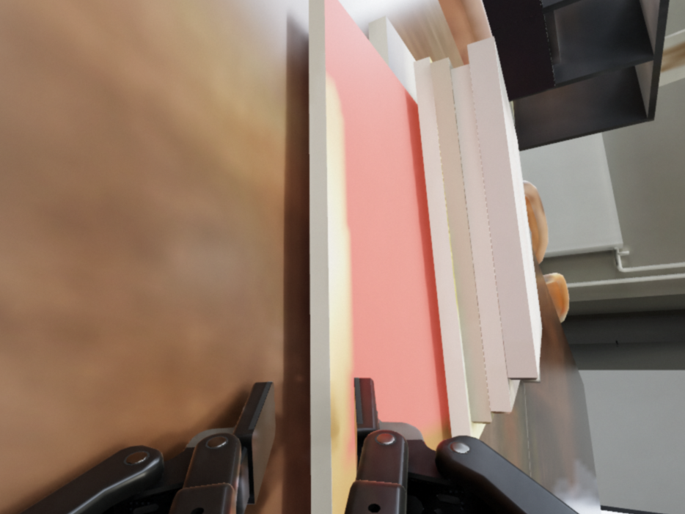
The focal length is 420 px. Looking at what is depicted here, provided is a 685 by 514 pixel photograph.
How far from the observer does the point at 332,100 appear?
197 millimetres

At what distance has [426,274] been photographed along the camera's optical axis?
27.9 cm

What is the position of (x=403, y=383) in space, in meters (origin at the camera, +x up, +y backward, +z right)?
(-0.067, -0.225, 0.033)

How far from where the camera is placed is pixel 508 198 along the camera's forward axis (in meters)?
0.257

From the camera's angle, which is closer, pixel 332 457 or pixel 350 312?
pixel 332 457

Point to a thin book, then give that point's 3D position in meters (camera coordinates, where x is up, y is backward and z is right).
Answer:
(428,145), at (0.074, -0.279, 0.057)

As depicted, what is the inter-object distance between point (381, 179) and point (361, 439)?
5.91 inches

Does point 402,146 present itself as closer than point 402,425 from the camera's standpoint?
No

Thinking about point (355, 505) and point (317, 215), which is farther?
point (317, 215)

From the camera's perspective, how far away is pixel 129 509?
0.101m

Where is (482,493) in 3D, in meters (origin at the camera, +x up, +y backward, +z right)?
(-0.053, -0.094, 0.031)

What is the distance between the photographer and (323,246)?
0.178m

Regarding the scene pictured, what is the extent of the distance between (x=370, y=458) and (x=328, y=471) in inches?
2.51

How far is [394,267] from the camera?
235mm

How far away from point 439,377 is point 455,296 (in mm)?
55

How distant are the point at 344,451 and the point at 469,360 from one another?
0.125 m

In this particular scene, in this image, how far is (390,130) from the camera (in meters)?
0.257

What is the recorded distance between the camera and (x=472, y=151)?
268 millimetres
